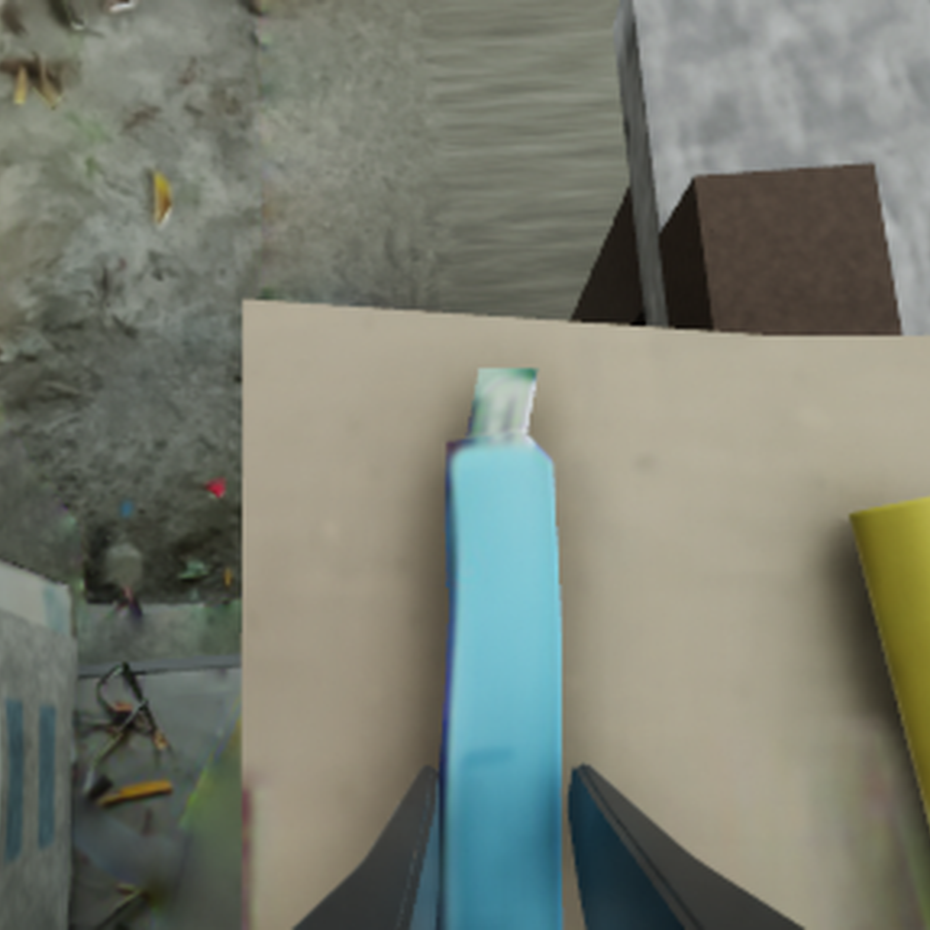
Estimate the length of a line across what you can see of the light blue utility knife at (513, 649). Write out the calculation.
Real span ≈ 1.9 cm
Opposite edges: (446, 649), (561, 649)
Apparent span = 561 − 446 = 115 px
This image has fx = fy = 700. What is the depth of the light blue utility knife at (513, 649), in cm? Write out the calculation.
Depth = focal length × real span / apparent span = 700 × 1.9 / 115 = 11.6 cm
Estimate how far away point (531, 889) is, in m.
0.110
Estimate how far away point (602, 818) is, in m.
0.091
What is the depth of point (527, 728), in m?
0.113
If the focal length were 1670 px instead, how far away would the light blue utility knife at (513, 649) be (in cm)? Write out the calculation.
Depth = focal length × real span / apparent span = 1670 × 1.9 / 115 = 27.6 cm
